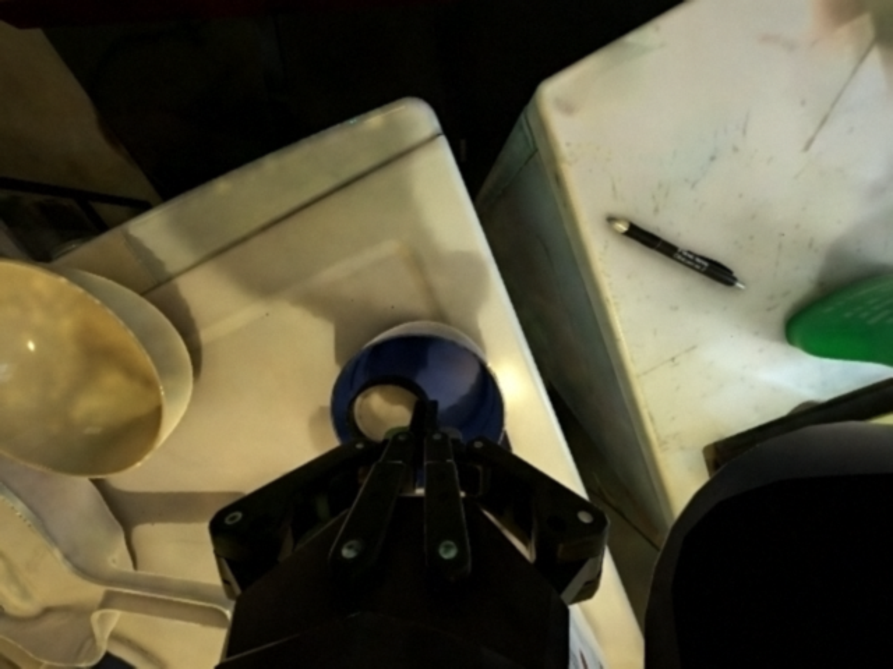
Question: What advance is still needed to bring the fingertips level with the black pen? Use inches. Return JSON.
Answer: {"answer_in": 4.1}

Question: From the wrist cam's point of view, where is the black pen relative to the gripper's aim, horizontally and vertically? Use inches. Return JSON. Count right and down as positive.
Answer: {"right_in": 8.2, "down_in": -4.1}

